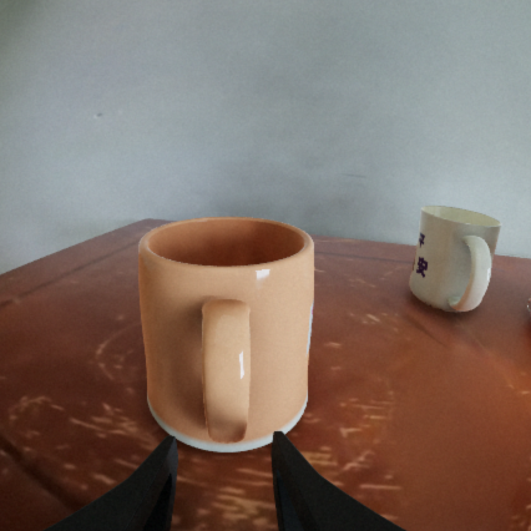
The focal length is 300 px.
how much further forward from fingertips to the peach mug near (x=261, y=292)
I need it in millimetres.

23 mm

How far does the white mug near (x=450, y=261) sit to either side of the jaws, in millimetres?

202 mm to the right

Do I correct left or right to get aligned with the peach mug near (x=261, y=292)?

right

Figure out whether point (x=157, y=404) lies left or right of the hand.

left

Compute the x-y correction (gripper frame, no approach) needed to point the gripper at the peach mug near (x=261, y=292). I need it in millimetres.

13 mm to the right, 55 mm up

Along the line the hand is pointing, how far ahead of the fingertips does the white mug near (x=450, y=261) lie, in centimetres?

13.5 cm

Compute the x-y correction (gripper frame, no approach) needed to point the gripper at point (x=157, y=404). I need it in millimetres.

35 mm to the left, 16 mm down

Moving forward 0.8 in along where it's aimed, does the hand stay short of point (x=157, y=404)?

yep

